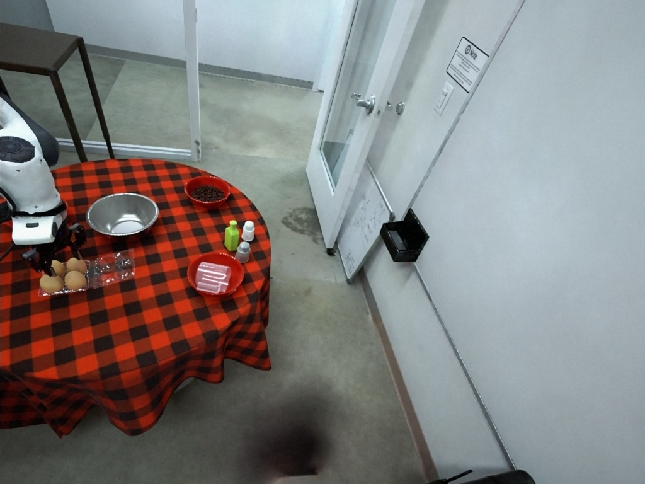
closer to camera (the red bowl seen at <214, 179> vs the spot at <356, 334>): The red bowl seen at <214, 179>
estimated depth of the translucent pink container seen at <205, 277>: 96 cm
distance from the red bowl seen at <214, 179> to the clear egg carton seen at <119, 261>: 48 cm
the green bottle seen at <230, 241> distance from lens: 110 cm
